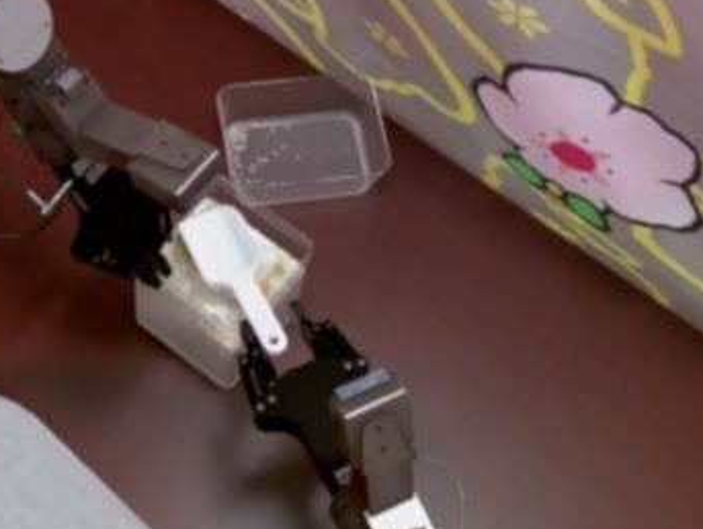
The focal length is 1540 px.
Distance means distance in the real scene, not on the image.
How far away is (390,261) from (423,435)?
0.158m

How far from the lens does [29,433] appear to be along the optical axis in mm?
560

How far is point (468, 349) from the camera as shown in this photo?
1319 mm

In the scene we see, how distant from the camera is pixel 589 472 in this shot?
128.5cm

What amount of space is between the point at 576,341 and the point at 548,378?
4.4 centimetres

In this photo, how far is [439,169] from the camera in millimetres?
1392

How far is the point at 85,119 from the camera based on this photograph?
3.409 feet

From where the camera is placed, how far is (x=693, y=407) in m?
1.321

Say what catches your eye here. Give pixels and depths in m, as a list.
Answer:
- small clear container (339, 167): 1.379 m
- white plastic scoop (236, 263): 1.219 m

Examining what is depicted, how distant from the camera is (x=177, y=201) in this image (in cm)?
99.4

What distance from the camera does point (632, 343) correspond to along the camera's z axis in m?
1.339

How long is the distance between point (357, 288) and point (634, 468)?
269mm

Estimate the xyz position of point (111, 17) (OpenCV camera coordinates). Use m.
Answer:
(-0.224, -0.231, 1.422)

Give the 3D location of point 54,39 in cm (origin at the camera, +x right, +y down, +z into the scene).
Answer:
(-20.2, -15.3, 103.2)
